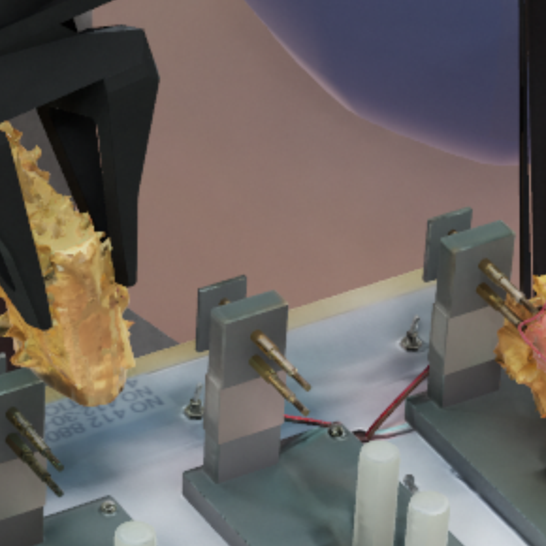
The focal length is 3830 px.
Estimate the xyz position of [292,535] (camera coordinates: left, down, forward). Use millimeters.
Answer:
(-7, 95, 1378)

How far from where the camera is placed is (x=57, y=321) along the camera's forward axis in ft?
4.005

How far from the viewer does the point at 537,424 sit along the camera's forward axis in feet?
4.724

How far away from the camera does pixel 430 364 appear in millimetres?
1443

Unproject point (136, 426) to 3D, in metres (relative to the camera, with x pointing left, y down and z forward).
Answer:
(0.052, 0.058, 1.444)

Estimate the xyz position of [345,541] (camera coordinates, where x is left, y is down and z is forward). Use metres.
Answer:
(-0.026, 0.097, 1.377)

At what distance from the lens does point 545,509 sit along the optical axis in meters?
1.397

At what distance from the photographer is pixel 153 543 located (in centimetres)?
129.5

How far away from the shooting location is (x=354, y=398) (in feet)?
4.806

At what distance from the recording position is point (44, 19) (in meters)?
1.169

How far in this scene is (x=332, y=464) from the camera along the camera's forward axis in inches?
55.66

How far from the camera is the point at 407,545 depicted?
1326mm
